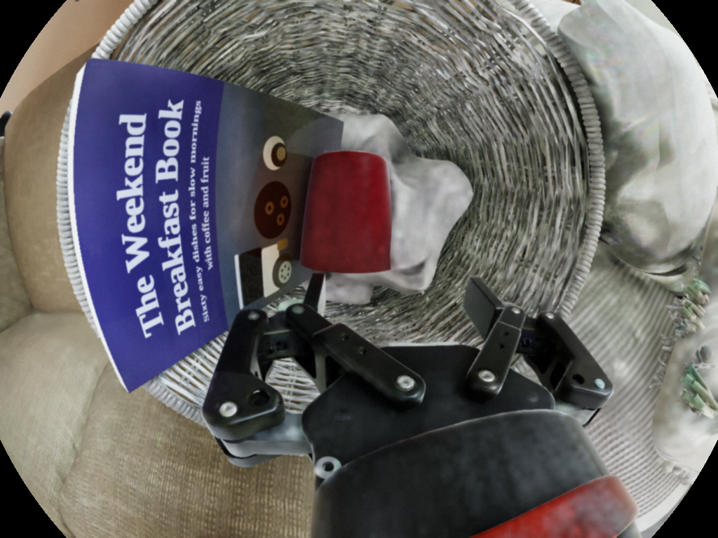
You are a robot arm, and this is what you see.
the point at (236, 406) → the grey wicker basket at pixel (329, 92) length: 27.6 cm.
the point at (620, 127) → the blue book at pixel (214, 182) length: 21.7 cm.
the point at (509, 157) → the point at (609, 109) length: 8.3 cm.
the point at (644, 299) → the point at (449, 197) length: 23.0 cm.
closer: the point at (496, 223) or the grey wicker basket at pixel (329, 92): The point at (496, 223).
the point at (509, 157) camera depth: 15.6 cm.
